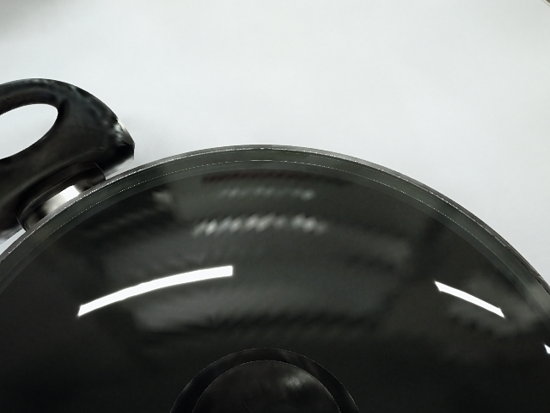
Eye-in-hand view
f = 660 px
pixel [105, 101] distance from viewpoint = 42 cm.
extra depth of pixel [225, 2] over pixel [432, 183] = 7 cm.
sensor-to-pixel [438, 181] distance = 40 cm.
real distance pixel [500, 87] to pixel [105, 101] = 26 cm.
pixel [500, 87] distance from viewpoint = 44 cm.
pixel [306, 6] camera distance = 47 cm.
